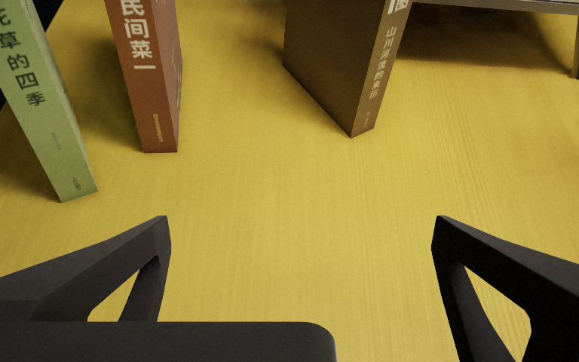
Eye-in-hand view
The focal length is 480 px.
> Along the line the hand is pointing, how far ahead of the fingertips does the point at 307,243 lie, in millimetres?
Approx. 292 millimetres
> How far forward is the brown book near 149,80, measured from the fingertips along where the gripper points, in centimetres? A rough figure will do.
Approx. 35 centimetres
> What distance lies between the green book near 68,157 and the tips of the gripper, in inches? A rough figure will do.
Approx. 16 inches
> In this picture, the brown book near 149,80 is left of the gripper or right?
Left
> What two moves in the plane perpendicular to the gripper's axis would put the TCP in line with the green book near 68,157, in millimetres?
230 millimetres left; 123 millimetres down
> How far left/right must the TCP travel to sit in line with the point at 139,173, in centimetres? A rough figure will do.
18 centimetres left
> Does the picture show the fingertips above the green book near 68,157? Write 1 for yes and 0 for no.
0
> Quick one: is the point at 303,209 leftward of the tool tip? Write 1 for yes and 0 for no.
0
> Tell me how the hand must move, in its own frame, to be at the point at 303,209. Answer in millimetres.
12 millimetres right; 203 millimetres down; 334 millimetres forward
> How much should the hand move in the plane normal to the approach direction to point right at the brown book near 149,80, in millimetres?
150 millimetres left; 56 millimetres down
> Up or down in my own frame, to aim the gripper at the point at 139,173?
Down
